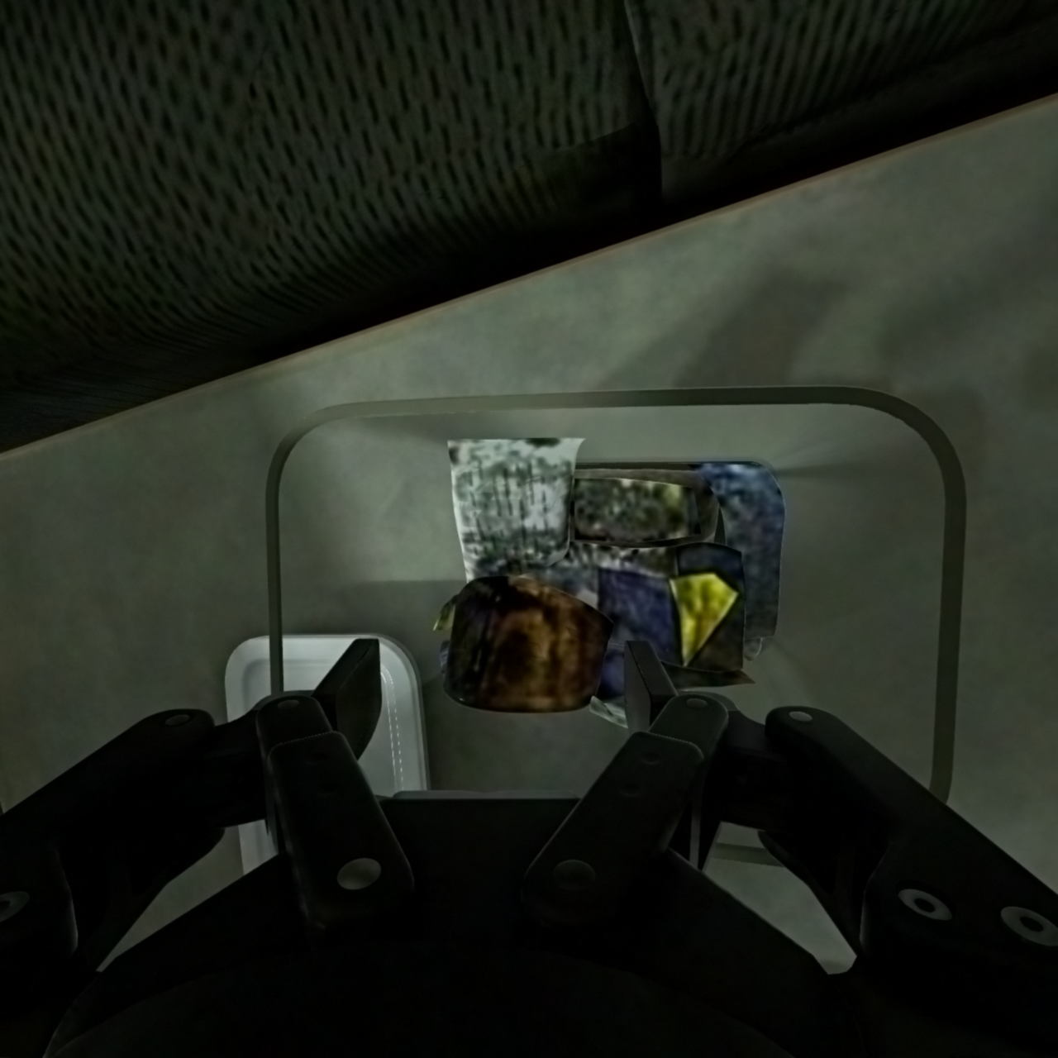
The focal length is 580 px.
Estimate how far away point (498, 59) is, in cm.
33.6
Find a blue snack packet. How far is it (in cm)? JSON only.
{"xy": [745, 498], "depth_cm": 22.3}
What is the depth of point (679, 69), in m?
0.323
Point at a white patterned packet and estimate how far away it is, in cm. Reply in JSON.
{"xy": [521, 517], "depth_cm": 21.3}
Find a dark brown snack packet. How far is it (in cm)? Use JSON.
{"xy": [527, 643], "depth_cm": 20.1}
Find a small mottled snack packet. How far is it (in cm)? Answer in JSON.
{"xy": [648, 507], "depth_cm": 21.8}
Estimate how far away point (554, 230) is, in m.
0.417
